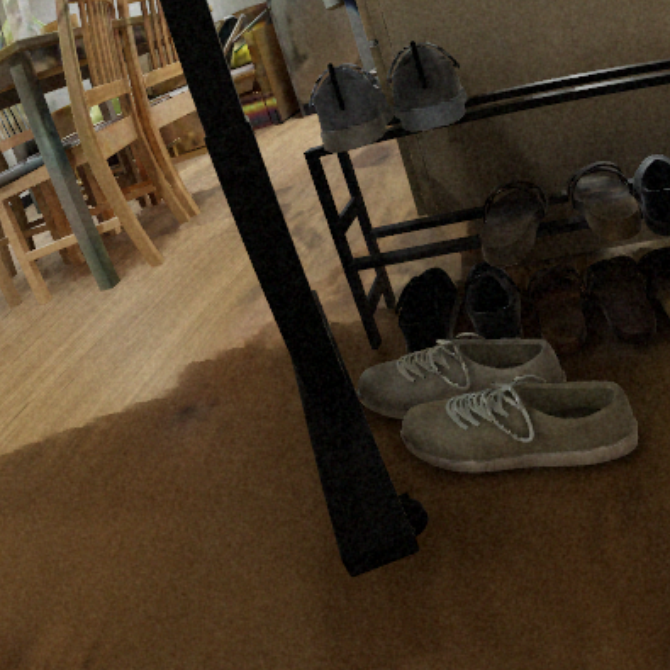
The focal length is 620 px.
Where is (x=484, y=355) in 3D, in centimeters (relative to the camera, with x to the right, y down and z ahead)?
(18.6, 2.6, 76.2)

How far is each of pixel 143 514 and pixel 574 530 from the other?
546mm

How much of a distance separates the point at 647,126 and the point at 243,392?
0.777 m

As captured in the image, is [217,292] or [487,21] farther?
[217,292]

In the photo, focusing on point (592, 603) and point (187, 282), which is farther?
point (187, 282)

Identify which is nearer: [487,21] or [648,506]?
[648,506]

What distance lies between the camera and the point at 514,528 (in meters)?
0.572

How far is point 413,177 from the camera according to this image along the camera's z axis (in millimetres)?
1031

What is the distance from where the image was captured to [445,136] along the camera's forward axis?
3.177ft

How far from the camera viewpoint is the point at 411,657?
489mm

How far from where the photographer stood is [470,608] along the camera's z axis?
1.679 ft

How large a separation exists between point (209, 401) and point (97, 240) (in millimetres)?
958

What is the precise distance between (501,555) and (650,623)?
0.161 m

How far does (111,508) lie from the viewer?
827 millimetres

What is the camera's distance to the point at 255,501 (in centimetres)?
74.6

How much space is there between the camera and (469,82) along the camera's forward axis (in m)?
0.909

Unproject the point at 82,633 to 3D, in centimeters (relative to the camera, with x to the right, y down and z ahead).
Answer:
(-30.0, 34.3, 62.8)
